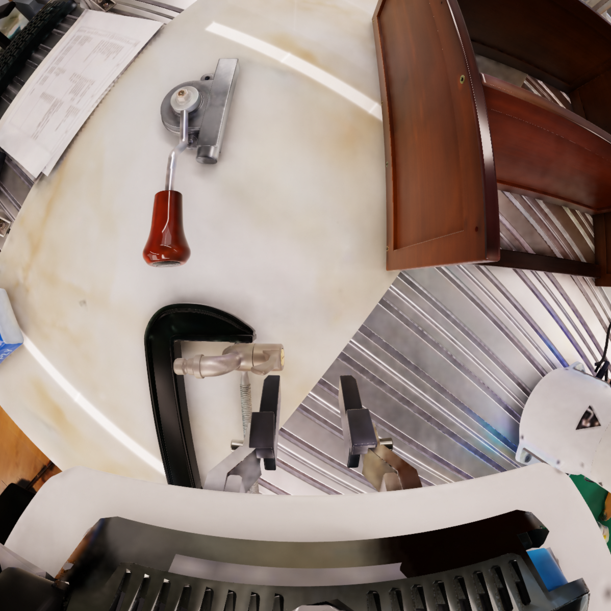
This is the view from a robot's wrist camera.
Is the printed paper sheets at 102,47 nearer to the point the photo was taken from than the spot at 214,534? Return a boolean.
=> False
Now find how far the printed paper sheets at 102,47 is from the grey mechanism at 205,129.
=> My estimate is 296 mm.
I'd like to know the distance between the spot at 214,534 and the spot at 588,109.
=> Roughly 726 mm.
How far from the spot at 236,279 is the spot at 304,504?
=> Straight line: 291 mm.
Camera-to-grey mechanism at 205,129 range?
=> It's 314 mm away.
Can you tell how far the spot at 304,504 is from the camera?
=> I'd say 84 mm.
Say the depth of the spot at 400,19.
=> It's about 243 mm away.
